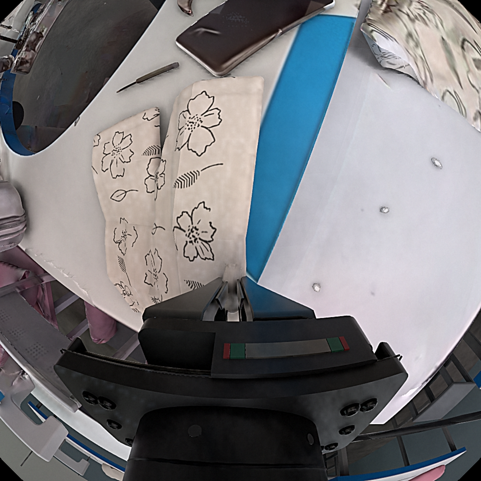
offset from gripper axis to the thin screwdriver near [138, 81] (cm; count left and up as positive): (+10, +17)
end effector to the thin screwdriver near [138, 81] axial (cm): 10
